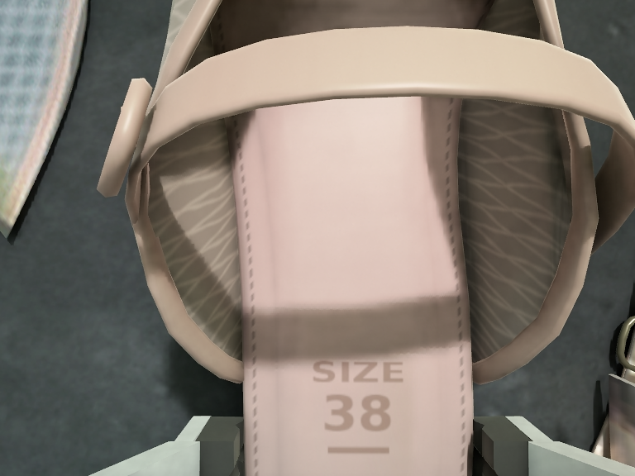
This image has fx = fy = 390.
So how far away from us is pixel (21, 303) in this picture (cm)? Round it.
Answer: Approximately 13 cm.
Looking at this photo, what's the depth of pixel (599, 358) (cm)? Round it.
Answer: 13 cm.
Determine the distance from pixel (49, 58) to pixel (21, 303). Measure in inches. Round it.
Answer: Estimated: 3 in.
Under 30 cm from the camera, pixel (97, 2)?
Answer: Yes
